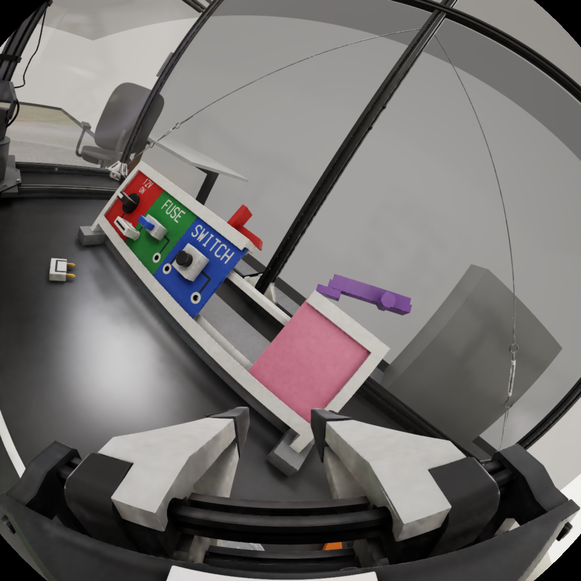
A string stretched from the spot at pixel (22, 406) to the link seen at (61, 270) would measure 18.4 cm.
Relative to the camera, the spot at pixel (275, 326) sits at a depth of 43.5 cm.
In this image, the spot at pixel (86, 208) is behind the spot at pixel (158, 320) by roughly 9.7 cm.
In the real scene, the spot at pixel (350, 475) and the spot at pixel (275, 326) are separated by 35.7 cm, point to point.
The 3D distance between the spot at pixel (86, 208) and the spot at pixel (254, 357) comes to 44.7 cm.
